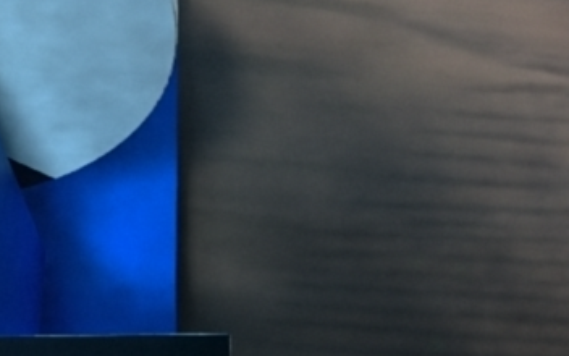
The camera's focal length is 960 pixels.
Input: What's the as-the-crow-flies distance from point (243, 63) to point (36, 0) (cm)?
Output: roughly 9.5 centimeters
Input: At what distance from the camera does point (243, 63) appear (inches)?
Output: roughly 8.1 inches
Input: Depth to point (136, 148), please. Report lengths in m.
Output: roughly 0.178 meters
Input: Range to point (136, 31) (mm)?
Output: roughly 118 millimeters
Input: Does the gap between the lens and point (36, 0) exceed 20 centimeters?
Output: nope
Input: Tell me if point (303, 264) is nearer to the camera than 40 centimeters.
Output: yep
